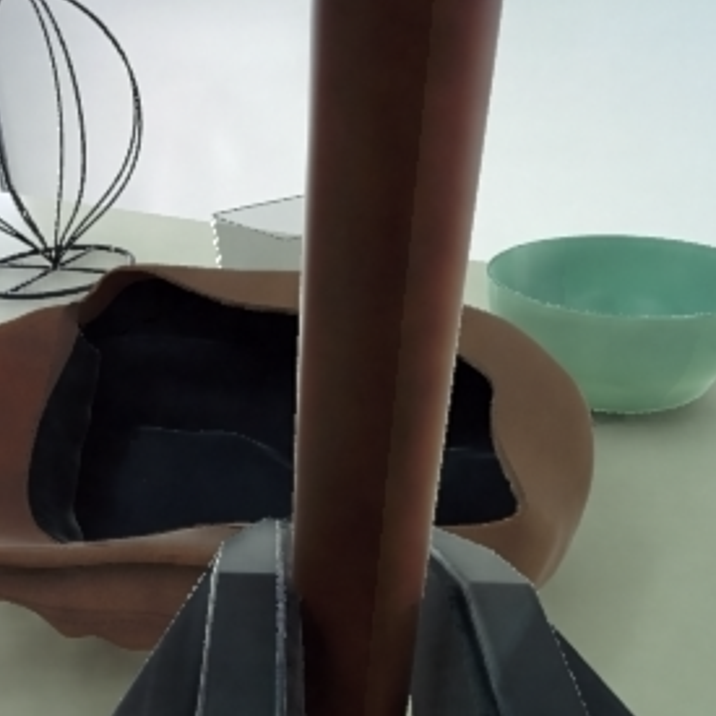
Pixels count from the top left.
The lateral correction needed for the green bowl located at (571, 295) is to the right.
Along where the gripper points, the separation between its tips and the green bowl is 373 mm.
